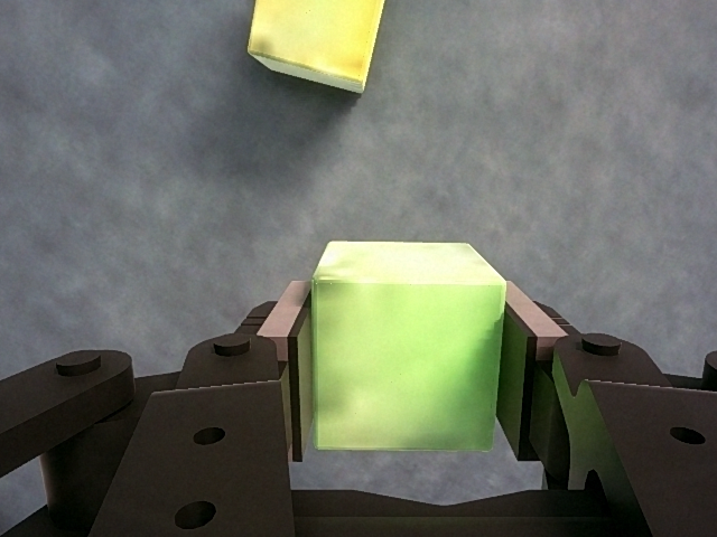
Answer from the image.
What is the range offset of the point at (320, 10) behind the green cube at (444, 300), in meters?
roughly 0.053m
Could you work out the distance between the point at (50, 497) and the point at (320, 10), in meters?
roughly 0.132m
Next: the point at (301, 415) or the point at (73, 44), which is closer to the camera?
the point at (301, 415)
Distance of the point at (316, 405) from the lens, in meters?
roughly 0.094m
